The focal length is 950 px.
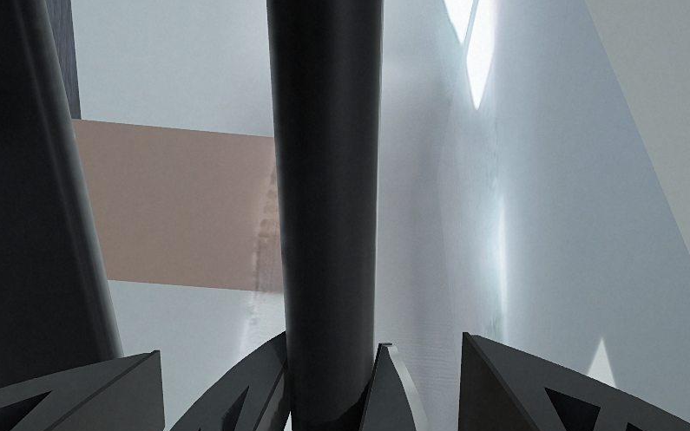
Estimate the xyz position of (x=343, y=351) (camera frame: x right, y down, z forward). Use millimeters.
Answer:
(0, 25, 172)

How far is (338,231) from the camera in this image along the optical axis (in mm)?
153

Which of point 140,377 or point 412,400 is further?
point 412,400

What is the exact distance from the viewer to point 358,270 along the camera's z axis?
160 millimetres

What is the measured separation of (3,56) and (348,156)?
2.10 inches

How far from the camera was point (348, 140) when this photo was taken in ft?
0.467

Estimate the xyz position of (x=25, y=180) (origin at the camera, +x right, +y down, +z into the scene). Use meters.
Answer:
(-0.052, -0.006, 0.156)

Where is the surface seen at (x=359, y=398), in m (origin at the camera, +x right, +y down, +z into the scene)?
(0.003, 0.035, 0.182)

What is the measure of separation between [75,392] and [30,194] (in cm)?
6.7

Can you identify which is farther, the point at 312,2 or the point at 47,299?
the point at 47,299

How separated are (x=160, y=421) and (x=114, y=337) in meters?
0.074

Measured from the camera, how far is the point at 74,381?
0.103 metres

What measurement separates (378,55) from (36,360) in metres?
0.095

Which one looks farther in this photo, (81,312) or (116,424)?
(81,312)

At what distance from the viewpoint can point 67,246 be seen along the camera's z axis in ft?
0.540

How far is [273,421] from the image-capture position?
192 mm

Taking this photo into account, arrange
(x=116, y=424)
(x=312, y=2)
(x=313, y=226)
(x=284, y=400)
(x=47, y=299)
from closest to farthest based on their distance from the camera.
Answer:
1. (x=116, y=424)
2. (x=312, y=2)
3. (x=313, y=226)
4. (x=47, y=299)
5. (x=284, y=400)

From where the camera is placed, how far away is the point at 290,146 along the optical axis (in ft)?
0.476

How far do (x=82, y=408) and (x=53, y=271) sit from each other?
0.079 meters

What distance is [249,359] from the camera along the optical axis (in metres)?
0.188

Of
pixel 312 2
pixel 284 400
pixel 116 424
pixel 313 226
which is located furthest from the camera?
pixel 284 400

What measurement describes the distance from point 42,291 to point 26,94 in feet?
0.140

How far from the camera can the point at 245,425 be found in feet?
0.604
